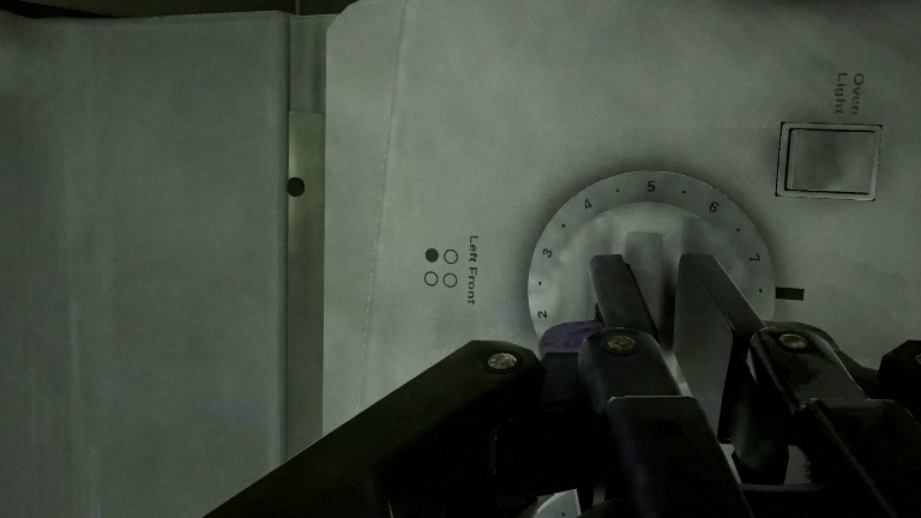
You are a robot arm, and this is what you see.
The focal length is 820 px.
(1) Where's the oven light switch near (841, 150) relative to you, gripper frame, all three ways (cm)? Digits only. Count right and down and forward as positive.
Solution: 4, -3, 2
